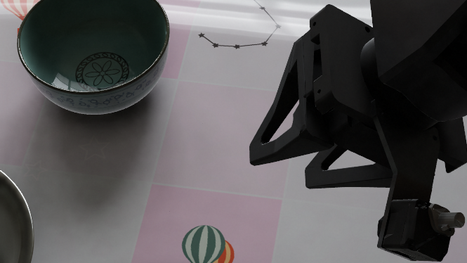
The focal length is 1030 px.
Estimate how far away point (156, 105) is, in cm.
78.1
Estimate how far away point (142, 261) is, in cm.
70.5
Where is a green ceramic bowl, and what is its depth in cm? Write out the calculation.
Position in the image: (86, 51)
Edges: (16, 46), (169, 46)
Span in pixels = 169 - 16 = 153 px
True span ≈ 11.1 cm
Depth = focal length × true span / span in pixels = 1030 × 11.1 / 153 = 74.7 cm
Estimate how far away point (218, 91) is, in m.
0.788
